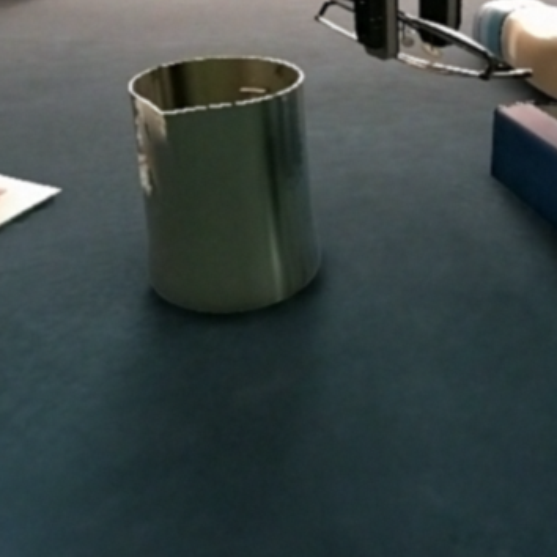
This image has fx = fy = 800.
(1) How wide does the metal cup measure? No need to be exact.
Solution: 2 inches
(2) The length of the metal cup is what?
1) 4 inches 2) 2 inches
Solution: 1
